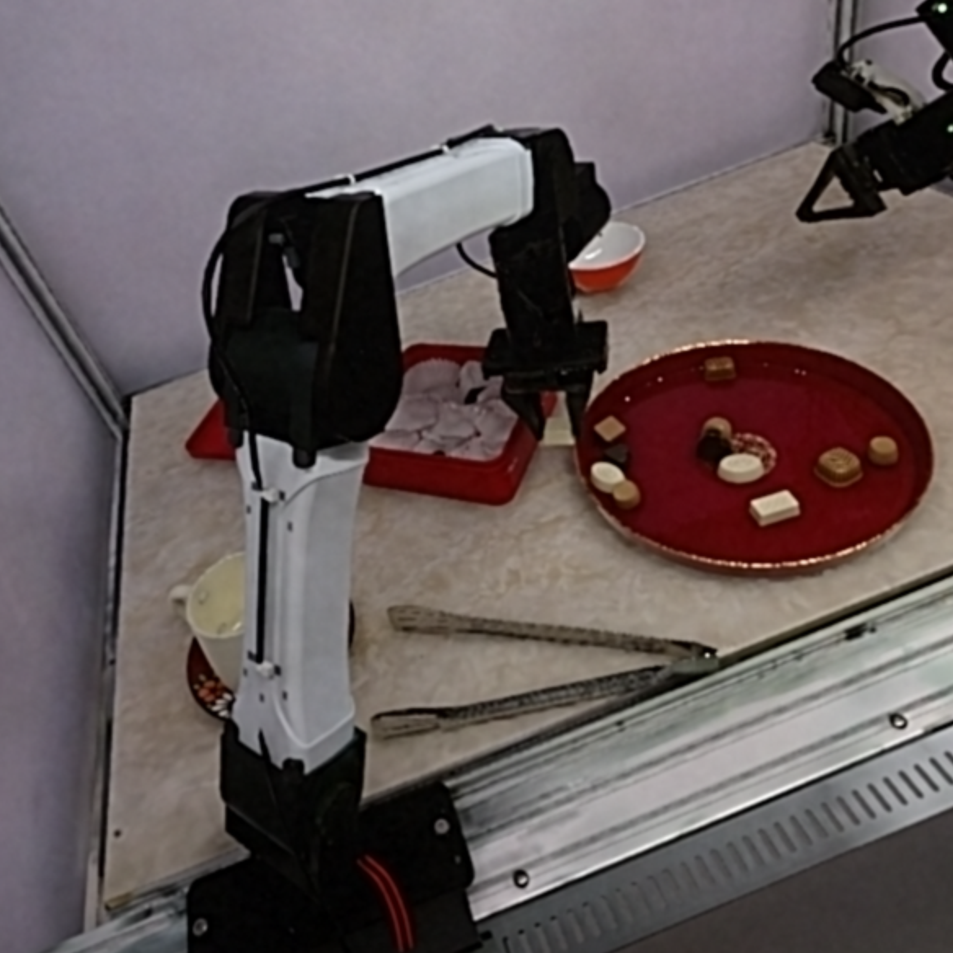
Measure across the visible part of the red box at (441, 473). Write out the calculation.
Real size ~ 16.7 cm
Edge pixels: (378, 486), (531, 457)
Size in pixels = sqrt((531 - 378)**2 + (486 - 457)**2) = 156 px
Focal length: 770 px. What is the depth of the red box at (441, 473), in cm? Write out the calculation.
Depth = focal length * real size / size in pixels = 770 * 16.7 / 156 = 82.4 cm
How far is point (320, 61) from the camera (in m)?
0.998
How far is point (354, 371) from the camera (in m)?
0.388
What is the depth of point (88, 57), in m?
0.933
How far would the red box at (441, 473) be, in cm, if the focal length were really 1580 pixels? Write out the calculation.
Depth = focal length * real size / size in pixels = 1580 * 16.7 / 156 = 169.1 cm
